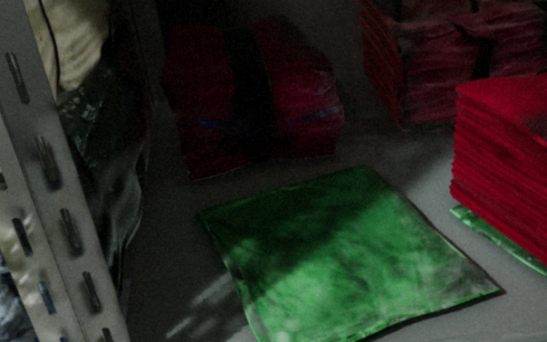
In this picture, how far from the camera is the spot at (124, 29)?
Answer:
780 millimetres
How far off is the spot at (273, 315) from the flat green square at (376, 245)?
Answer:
125 millimetres
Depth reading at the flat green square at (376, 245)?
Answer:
555 millimetres
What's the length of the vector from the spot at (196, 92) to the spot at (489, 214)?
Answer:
334 millimetres
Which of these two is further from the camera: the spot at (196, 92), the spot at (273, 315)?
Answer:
the spot at (196, 92)
